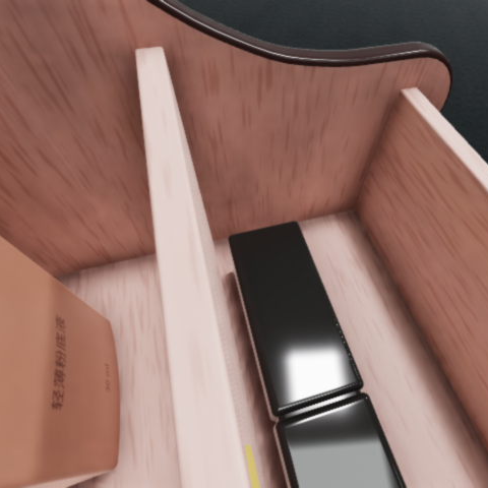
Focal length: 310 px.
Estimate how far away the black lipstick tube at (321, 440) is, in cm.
5.8
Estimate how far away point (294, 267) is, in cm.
7.5
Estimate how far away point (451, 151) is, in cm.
6.3
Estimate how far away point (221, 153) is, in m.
0.074
